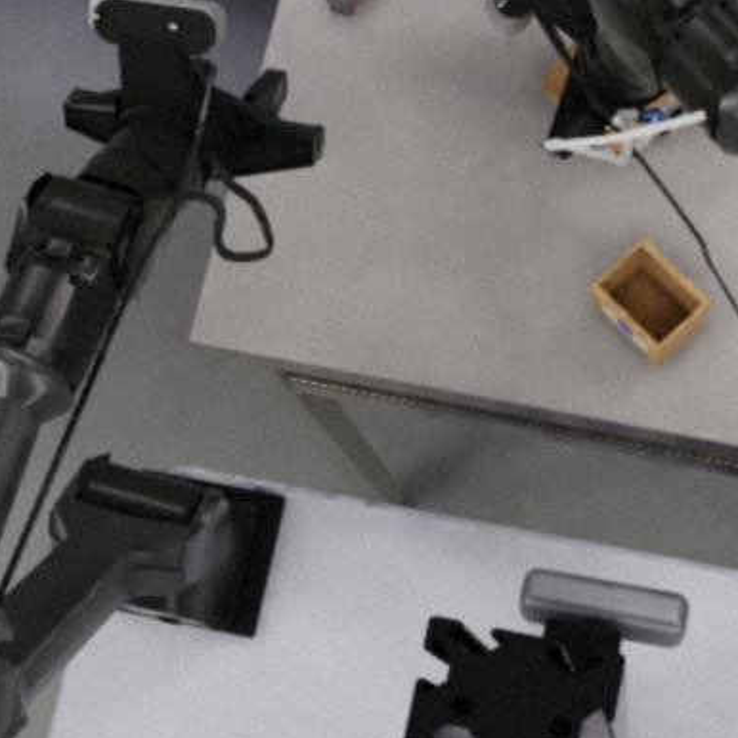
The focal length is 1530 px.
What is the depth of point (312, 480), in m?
1.914
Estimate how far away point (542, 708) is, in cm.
45.5
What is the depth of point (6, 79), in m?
2.096
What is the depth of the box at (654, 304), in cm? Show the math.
True size ≈ 7.3 cm
Endpoints: (613, 263), (688, 338)
Size in pixels = sqrt((688 - 613)^2 + (338 - 263)^2) = 106 px
Distance from the camera = focal length * true size / size in pixels = 1530 * 7.3 / 106 = 105.4 cm
